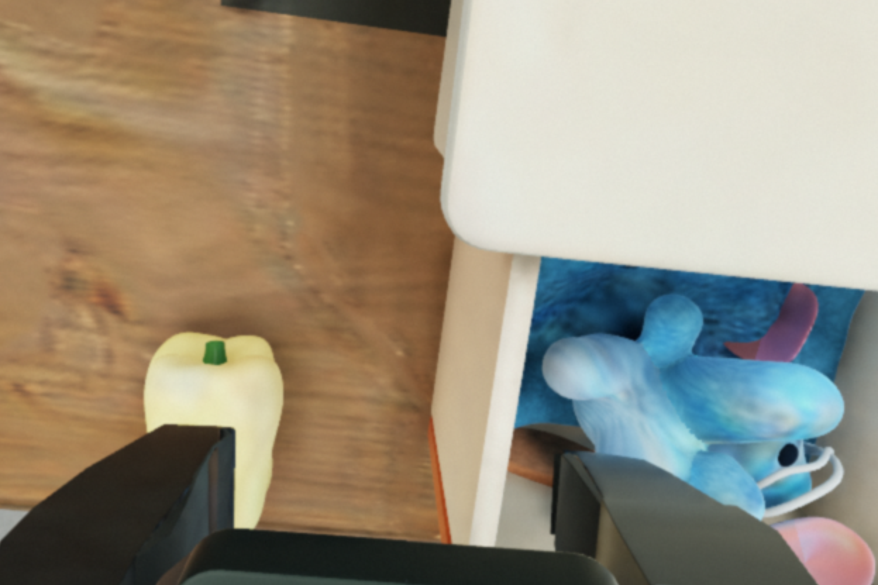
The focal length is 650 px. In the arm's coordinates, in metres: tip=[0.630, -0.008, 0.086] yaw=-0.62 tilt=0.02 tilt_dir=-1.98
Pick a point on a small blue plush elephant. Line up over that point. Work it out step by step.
Small blue plush elephant: pixel (749, 433)
Where the gripper would land: (385, 270)
Error right in the image ≈ 0.080 m
Error up in the image ≈ -0.013 m
Image right, in the arm's axes = (cos(yaw), sin(yaw)) = (cos(-0.62), sin(-0.62)) = (0.814, -0.581)
Image up, in the arm's axes = (-sin(yaw), cos(yaw)) = (0.581, 0.814)
Move = error right × image right + error up × image up = 0.080 × (0.814, -0.581) + (-0.013) × (0.581, 0.814) = (0.058, -0.057) m
New position = tip + move = (0.630, -0.008) + (0.058, -0.057) = (0.688, -0.065) m
Length of the move = √(0.058² + (-0.057)²) = 0.081 m
Already lined up (within 0.02 m)? 0.081 ≥ 0.02, so no
